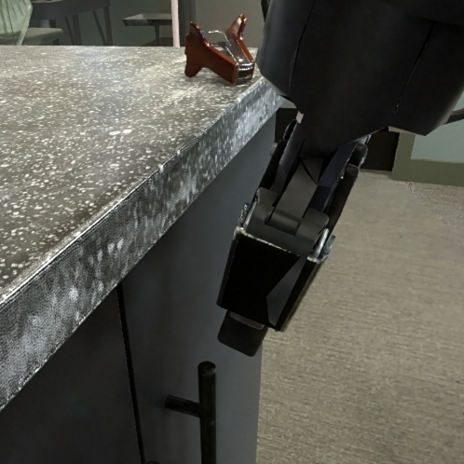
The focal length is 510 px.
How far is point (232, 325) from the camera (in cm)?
25.4
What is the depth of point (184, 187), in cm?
26.8
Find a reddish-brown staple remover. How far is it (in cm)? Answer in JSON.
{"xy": [230, 68], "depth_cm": 35.0}
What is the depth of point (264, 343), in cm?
144.3
